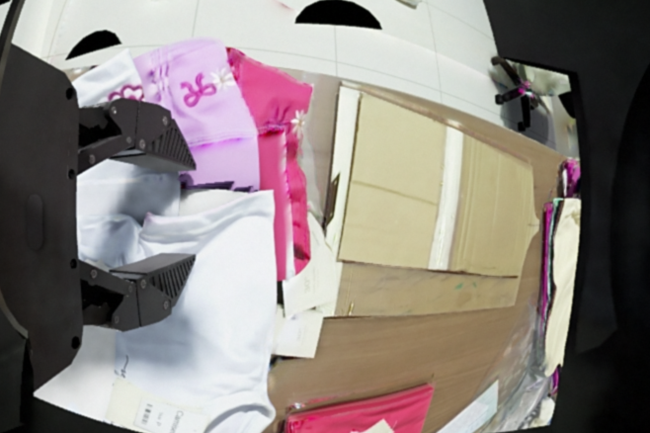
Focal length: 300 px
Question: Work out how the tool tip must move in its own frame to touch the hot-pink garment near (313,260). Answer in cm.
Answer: 9.4 to the right; 5.0 down; 10.5 forward

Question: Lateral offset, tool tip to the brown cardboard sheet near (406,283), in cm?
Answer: 21.0 to the right

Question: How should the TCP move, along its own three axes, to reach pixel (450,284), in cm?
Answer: 28.8 to the right; 9.7 down; 18.3 forward

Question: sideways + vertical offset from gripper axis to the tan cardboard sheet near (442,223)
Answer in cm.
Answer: 25.9 to the right; 1.3 down

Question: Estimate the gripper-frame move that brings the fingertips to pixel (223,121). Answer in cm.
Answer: 2.5 to the right; 7.0 up; 2.2 forward

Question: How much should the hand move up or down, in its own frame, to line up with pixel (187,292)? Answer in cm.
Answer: 6.0 down

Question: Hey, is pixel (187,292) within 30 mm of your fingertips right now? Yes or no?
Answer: no

